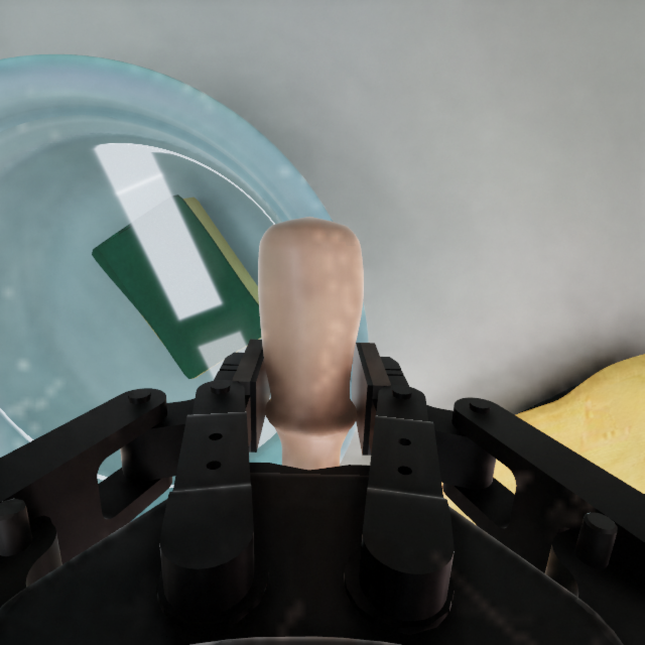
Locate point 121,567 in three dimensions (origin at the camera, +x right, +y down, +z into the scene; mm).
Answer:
(-28, 35, 64)

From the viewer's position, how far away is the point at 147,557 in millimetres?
66

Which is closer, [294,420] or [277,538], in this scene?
[277,538]

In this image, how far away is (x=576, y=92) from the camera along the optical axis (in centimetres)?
26.3

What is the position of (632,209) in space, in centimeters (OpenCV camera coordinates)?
(19.2, -7.0, 28.2)

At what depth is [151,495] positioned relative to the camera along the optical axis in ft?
0.359

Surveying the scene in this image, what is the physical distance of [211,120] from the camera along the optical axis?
0.181 metres

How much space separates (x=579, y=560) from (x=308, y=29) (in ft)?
0.913

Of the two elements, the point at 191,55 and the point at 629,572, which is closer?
the point at 629,572

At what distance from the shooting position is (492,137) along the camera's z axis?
0.892 ft

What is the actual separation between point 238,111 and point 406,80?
100 mm

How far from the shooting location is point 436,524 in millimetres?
63

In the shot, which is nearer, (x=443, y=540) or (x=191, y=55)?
(x=443, y=540)

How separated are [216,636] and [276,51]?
28.3cm

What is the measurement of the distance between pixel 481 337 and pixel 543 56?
16.9 cm

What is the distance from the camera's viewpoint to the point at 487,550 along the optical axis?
0.070m

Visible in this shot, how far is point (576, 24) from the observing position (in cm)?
25.3
